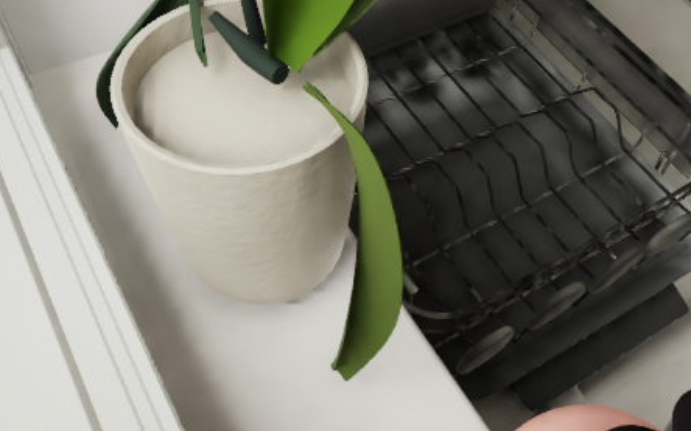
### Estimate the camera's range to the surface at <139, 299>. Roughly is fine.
The surface at <139, 299> sits about 34 centimeters away.

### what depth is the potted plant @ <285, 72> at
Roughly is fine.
Depth: 26 centimeters.

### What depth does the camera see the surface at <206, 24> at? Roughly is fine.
It's roughly 29 centimeters from the lens.

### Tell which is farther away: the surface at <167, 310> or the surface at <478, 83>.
Looks like the surface at <478, 83>.

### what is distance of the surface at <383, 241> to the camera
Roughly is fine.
24 centimeters from the camera.

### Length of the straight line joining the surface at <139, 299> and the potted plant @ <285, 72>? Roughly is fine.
Roughly 13 centimeters in a straight line.

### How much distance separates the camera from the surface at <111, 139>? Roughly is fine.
Depth: 39 centimeters.

